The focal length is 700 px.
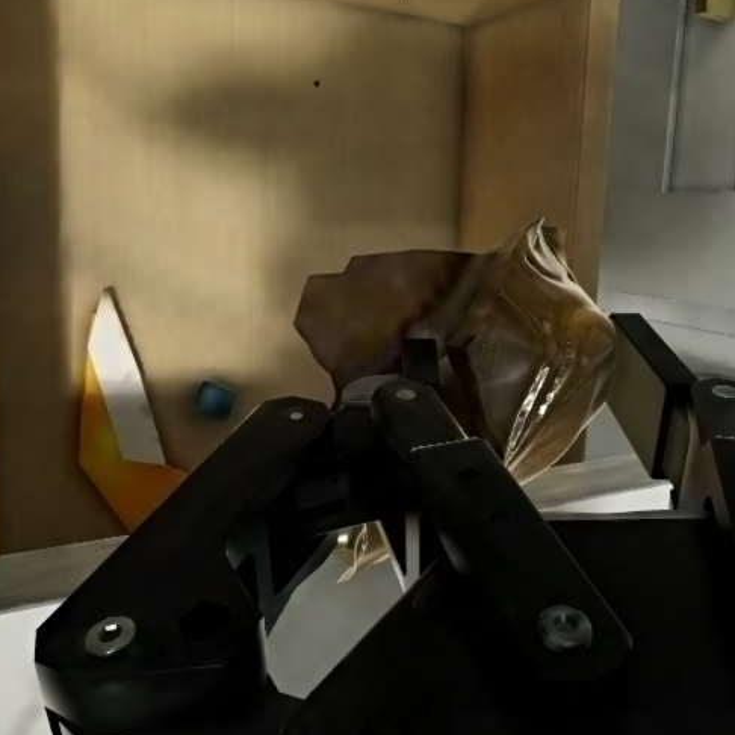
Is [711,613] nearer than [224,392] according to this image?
Yes

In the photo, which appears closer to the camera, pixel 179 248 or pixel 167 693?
pixel 167 693

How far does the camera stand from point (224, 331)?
0.375m

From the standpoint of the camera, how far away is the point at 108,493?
35.8cm

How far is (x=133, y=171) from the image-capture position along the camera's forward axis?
1.114ft

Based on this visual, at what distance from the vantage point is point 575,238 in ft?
1.094

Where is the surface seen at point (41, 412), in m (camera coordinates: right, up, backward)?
(-0.155, -0.021, -0.345)

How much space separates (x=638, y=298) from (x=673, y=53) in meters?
0.178

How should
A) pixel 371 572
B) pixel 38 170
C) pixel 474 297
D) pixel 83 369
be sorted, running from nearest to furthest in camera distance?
pixel 474 297 → pixel 371 572 → pixel 38 170 → pixel 83 369

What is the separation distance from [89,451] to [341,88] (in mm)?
228

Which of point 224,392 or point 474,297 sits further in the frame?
point 224,392

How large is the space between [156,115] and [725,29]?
1.172 ft

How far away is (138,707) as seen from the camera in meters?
0.075

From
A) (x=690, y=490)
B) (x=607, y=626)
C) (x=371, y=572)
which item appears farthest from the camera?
(x=371, y=572)

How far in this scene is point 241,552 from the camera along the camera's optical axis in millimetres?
97

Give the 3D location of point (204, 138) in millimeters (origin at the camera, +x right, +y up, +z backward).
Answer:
(-81, 115, -350)

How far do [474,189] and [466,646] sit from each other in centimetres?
35.9

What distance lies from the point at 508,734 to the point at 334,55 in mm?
365

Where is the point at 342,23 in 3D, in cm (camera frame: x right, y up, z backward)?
(-1.3, 18.5, -36.8)

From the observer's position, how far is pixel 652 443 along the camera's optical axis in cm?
13.6

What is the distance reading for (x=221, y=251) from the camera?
0.366m

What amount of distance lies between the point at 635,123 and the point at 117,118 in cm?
35.9

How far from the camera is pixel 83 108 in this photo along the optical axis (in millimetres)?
325
